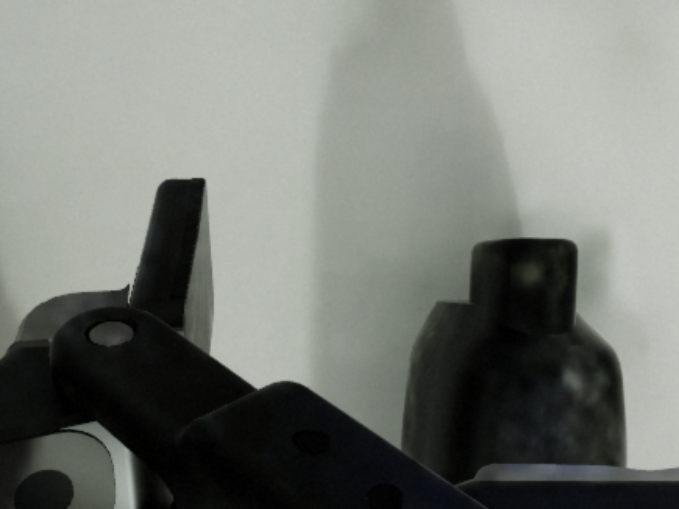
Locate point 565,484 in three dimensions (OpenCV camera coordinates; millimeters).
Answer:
(19, 20, 100)

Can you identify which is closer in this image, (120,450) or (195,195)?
(120,450)

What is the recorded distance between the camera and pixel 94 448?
0.11m

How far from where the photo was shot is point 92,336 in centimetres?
11.2

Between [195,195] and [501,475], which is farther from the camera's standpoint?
[195,195]

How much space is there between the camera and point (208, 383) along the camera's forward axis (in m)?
0.11

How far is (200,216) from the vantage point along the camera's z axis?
14.2 centimetres

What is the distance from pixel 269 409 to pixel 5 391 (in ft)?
0.11

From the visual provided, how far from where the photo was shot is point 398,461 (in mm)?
90

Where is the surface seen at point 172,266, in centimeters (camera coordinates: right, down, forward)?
(-1.9, 0.1, 13.0)

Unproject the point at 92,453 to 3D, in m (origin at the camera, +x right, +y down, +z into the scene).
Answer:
(-0.024, 0.019, 0.112)

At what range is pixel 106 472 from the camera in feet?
0.37

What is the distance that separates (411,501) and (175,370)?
3.1 centimetres

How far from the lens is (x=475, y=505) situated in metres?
0.09

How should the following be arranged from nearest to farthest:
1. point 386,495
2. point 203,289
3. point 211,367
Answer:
point 386,495
point 211,367
point 203,289

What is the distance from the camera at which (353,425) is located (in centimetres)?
9.4

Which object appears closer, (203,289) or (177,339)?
(177,339)

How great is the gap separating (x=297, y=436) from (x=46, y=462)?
0.101ft

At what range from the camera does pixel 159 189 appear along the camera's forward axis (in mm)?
149

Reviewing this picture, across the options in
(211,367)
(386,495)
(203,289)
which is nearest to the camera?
(386,495)

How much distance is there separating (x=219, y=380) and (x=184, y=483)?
12mm

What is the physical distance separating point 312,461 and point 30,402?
0.119 feet
